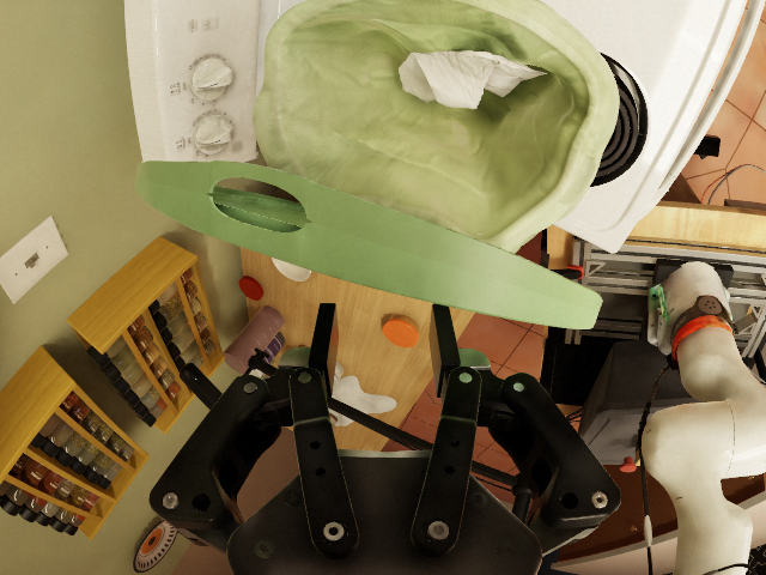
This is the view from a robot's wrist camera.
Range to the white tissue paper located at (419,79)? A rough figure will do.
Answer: 36 centimetres
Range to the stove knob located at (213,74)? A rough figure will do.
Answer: 35 centimetres
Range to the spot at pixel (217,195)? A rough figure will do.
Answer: 27 centimetres
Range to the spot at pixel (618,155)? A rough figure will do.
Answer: 39 centimetres
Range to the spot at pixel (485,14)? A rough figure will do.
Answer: 21 centimetres
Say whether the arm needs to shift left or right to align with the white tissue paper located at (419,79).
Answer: right
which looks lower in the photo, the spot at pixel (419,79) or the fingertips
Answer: the fingertips
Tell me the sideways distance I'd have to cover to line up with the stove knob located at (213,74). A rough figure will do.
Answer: 19 centimetres to the left
